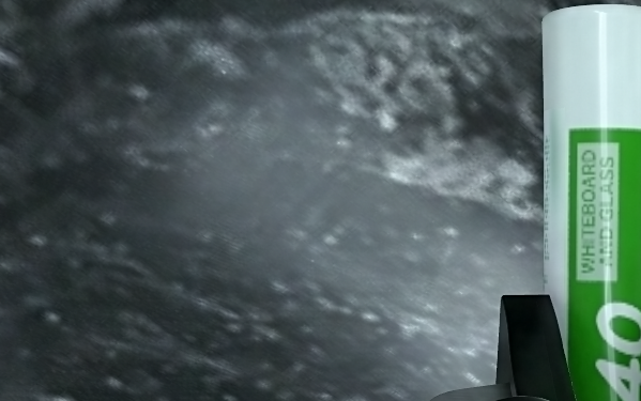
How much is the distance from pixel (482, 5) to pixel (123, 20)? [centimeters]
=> 7.9 cm.
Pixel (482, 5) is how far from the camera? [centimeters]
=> 23.7 cm.
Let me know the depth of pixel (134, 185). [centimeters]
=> 26.9 cm.
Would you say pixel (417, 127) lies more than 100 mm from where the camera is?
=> Yes.
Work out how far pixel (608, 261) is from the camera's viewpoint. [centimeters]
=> 15.7 cm.
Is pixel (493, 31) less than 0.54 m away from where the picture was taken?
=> Yes.
